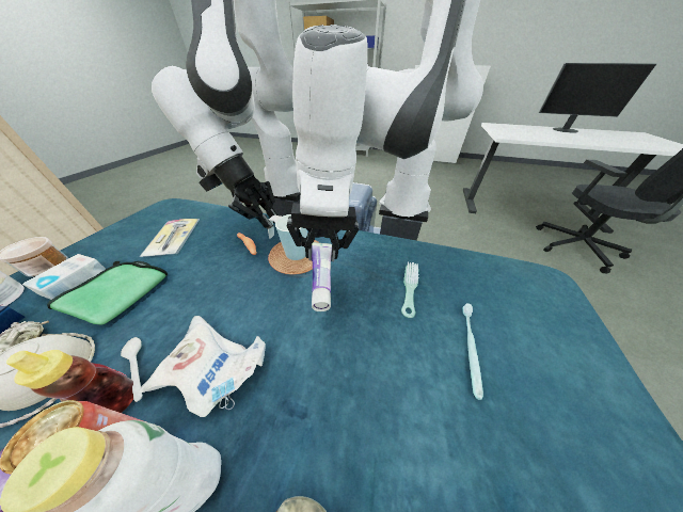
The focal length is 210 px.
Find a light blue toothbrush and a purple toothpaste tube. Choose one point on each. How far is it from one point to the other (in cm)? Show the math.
Light blue toothbrush: at (474, 364), depth ≈ 37.7 cm
Purple toothpaste tube: at (320, 272), depth ≈ 41.5 cm
Offset across the image ≈ 32.2 cm
Depth offset = 41.5 - 37.7 = 3.8 cm
Distance = √(offset across the image² + depth offset²) = √(32.2² + 3.8²) = 32.4 cm
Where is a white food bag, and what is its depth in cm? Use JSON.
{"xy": [194, 354], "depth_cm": 34.2}
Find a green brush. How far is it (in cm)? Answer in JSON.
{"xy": [413, 277], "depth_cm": 53.6}
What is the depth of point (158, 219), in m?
0.74
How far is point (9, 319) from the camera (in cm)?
43.2
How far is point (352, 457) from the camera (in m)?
0.30
